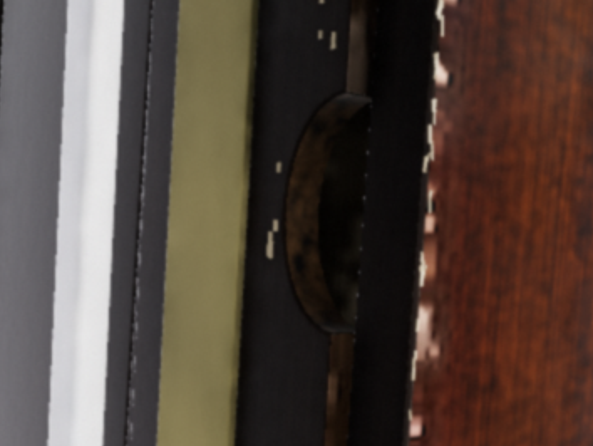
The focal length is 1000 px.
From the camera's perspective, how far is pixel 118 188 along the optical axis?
26.4 centimetres

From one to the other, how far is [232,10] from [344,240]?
0.087 meters

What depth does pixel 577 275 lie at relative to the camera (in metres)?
0.206

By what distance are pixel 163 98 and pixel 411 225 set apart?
0.084 meters

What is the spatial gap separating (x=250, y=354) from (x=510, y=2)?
0.086 meters

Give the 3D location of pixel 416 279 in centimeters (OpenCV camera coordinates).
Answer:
(2.1, 1.0, 17.7)

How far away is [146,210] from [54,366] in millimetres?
52

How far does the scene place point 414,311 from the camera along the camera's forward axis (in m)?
0.177

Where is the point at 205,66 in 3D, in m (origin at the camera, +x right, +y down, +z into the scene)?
(-0.020, -0.034, 0.221)

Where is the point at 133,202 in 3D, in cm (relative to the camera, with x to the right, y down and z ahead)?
(-4.2, -0.5, 25.8)

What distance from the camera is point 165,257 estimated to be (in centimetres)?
23.5

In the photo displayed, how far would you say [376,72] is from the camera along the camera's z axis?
7.41 inches

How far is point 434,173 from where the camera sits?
0.178m

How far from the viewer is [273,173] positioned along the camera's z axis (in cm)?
20.4

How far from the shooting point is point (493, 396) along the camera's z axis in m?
0.191

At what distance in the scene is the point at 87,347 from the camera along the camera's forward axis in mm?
197

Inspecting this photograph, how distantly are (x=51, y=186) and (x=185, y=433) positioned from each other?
105 millimetres
